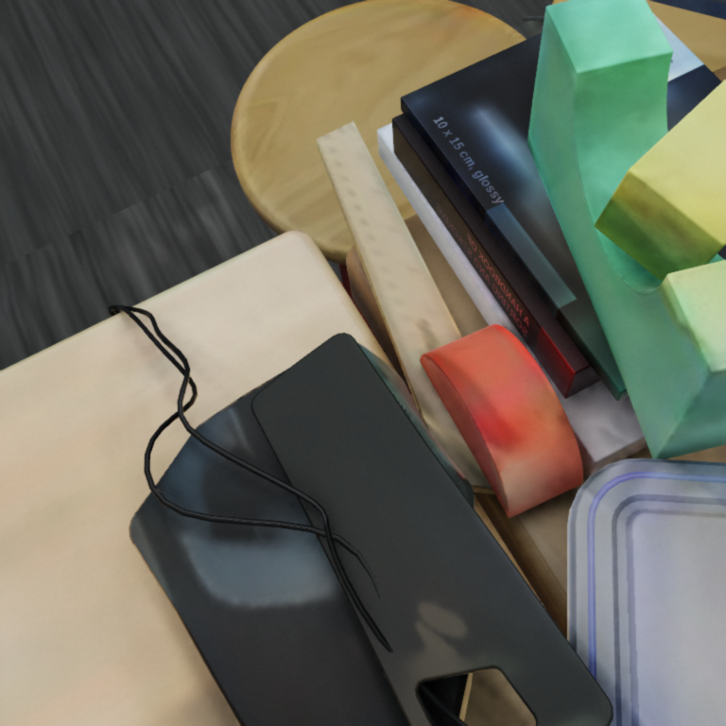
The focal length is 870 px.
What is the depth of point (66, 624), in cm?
36.1
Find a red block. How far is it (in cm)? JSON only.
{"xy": [520, 411], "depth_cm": 34.0}
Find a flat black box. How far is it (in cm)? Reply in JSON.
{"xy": [455, 118], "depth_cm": 39.4}
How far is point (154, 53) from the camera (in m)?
1.881
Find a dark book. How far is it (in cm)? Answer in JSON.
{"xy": [467, 233], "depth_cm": 38.3}
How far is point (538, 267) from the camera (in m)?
0.356
